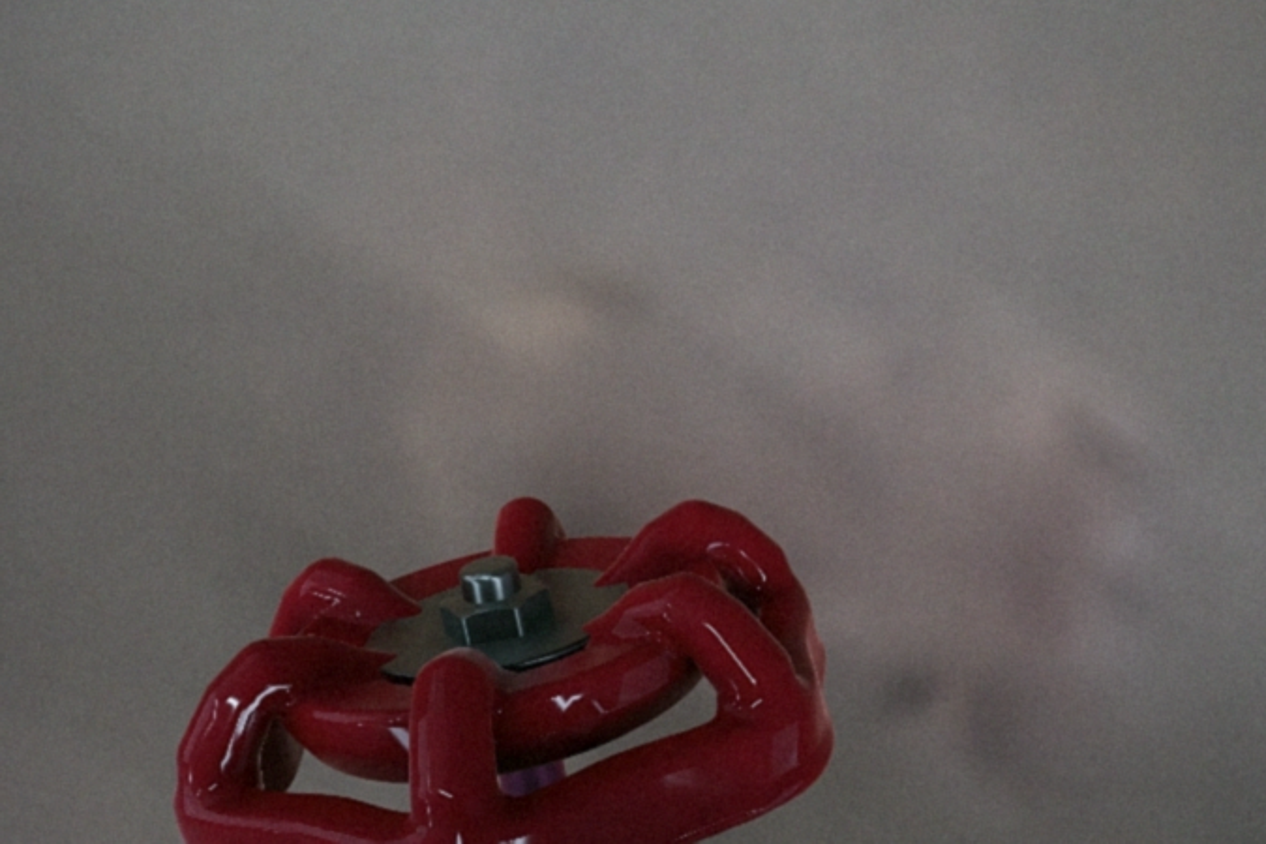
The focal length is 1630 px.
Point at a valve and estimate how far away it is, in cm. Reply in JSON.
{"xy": [625, 644], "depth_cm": 12.1}
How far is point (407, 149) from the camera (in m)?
0.211
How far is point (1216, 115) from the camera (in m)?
0.207
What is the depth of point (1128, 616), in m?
0.212
